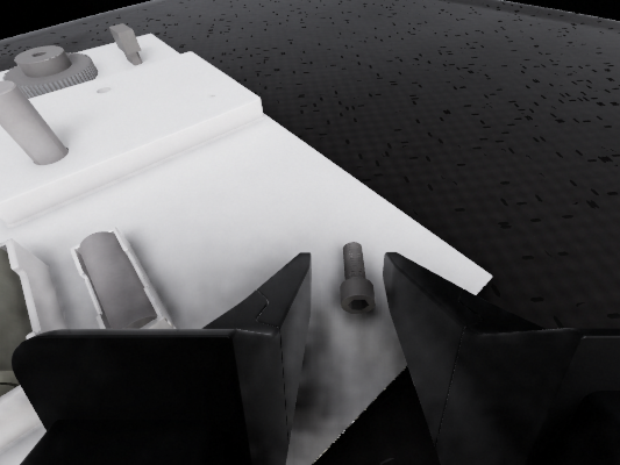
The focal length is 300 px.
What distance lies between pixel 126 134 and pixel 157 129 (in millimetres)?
17

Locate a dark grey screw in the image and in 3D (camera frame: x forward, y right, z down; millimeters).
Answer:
[361, 301], at (115, 20, 26)

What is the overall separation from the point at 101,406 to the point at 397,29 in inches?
15.46

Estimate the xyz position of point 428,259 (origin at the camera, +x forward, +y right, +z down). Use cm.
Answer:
(13.1, 5.1, 1.2)

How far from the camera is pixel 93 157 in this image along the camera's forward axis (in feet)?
0.53

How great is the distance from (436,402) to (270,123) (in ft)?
0.60

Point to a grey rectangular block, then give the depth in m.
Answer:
(130, 43), 0.255 m

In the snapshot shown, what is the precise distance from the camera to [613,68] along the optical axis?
0.834 feet

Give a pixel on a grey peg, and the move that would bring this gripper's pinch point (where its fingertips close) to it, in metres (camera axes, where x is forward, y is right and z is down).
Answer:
(29,130), offset (0.036, -0.148, -0.061)

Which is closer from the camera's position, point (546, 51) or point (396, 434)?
point (396, 434)

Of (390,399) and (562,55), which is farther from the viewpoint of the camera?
(562,55)

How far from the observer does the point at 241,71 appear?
0.27 m

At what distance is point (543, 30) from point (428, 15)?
0.393 ft

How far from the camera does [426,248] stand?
0.441 ft

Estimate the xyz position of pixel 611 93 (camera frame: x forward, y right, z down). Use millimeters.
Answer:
(228, 230, -106)

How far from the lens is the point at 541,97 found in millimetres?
228

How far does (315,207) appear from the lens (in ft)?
0.50

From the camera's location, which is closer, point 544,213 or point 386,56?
point 544,213

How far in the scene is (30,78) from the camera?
9.27 inches

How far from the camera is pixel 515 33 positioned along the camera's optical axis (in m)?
0.31

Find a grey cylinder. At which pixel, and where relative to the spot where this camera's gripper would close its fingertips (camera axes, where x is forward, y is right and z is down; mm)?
(137,310), offset (-7, -72, 14)
